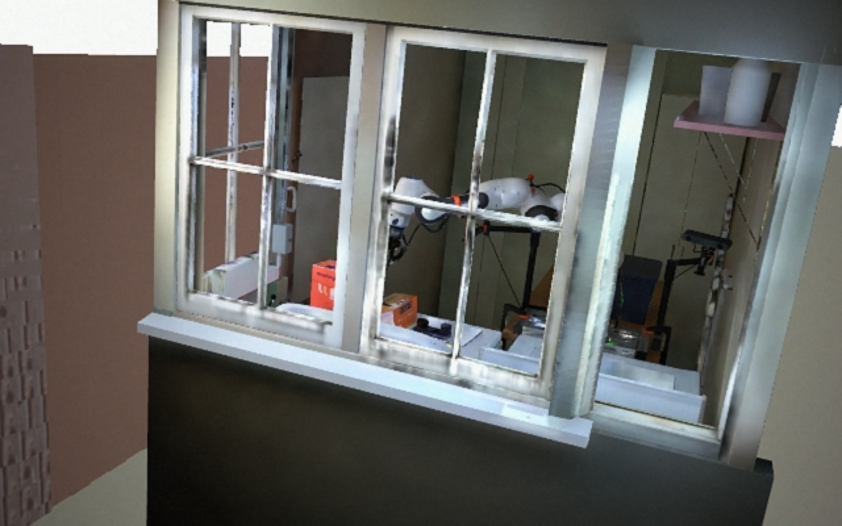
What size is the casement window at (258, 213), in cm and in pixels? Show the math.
True size ≈ 92.6 cm
Edge pixels: (250, 327), (274, 13)
Size in pixels = √((274 − 250)² + (327 − 13)²) = 315 px
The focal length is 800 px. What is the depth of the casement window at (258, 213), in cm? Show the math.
Depth = focal length × true size / size in pixels = 800 × 92.6 / 315 = 235.2 cm
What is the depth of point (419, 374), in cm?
226.7
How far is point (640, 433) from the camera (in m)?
2.073
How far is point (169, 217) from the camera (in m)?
2.442
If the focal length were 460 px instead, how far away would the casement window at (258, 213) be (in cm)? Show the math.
Depth = focal length × true size / size in pixels = 460 × 92.6 / 315 = 135.2 cm
